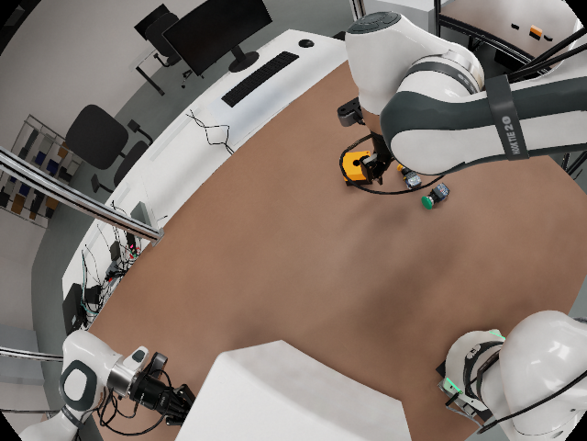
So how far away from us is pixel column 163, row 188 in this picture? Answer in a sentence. Its depth is about 0.993 meters.
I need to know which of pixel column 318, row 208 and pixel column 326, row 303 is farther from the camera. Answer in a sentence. Pixel column 318, row 208 is deeper.
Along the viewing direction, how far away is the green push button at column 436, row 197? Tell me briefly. Roughly 0.549 meters from the viewpoint.
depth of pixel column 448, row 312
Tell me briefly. Estimated at 0.470 meters.
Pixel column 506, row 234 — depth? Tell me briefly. Depth: 0.466 meters.
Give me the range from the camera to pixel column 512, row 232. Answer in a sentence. The depth is 0.461 meters.
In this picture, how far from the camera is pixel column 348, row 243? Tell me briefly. Depth: 0.619 meters.
